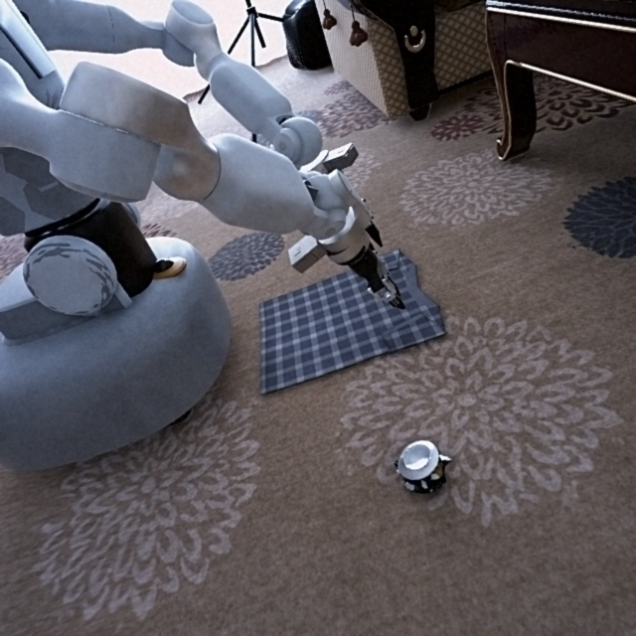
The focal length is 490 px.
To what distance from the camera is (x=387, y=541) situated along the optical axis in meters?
0.684

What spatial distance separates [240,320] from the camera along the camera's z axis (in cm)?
120.8

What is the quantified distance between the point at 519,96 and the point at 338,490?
107.6 cm

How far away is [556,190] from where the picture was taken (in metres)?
1.198

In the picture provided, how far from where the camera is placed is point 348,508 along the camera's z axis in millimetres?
740

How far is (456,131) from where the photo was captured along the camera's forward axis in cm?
164.3

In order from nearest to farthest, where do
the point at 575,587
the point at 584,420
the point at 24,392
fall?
the point at 575,587, the point at 584,420, the point at 24,392

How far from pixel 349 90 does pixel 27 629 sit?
93.67 inches

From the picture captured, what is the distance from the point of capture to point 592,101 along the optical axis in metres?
1.491

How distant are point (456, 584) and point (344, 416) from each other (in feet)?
1.084

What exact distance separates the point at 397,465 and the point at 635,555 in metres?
0.305

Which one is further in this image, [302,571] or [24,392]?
[24,392]

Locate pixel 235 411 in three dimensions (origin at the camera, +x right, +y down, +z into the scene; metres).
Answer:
(-0.165, 0.187, 0.973)

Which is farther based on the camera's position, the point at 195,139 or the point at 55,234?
the point at 55,234

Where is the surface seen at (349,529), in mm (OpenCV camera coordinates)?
(46, 309, 715)

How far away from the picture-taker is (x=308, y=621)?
2.092 ft

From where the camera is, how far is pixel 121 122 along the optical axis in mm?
422
